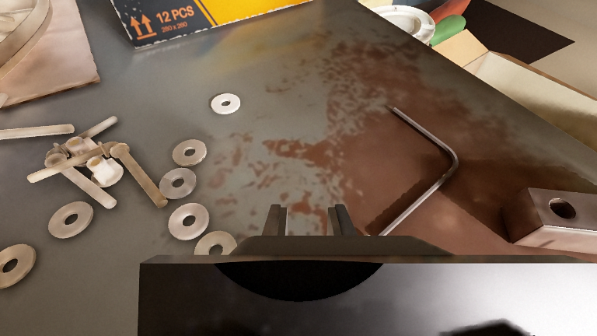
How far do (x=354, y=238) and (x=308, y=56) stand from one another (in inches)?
13.15

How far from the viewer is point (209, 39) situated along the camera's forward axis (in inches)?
14.00

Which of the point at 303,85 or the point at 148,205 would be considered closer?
the point at 148,205

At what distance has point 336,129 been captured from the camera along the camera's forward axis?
262 mm

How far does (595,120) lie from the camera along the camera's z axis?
111.2 cm

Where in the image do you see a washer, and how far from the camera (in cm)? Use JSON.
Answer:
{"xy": [57, 225], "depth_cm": 20.0}

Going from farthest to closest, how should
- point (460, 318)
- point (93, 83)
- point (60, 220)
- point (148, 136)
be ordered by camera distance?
point (93, 83)
point (148, 136)
point (60, 220)
point (460, 318)

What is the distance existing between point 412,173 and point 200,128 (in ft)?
0.642

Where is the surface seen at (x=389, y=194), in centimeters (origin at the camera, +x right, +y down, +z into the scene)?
(7.2, 2.1, 22.0)

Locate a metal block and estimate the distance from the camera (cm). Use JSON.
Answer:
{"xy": [542, 222], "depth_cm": 17.2}

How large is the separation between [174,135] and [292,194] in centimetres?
12.7

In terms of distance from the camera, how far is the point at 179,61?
327 millimetres

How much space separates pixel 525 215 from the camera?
0.185 metres

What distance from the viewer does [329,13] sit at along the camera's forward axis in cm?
39.8

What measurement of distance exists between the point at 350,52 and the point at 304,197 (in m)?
0.212

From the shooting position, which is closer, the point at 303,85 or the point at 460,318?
the point at 460,318

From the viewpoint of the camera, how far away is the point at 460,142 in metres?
0.253

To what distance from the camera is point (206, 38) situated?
35.7cm

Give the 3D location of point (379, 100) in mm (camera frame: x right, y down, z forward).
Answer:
(84, -70, 286)
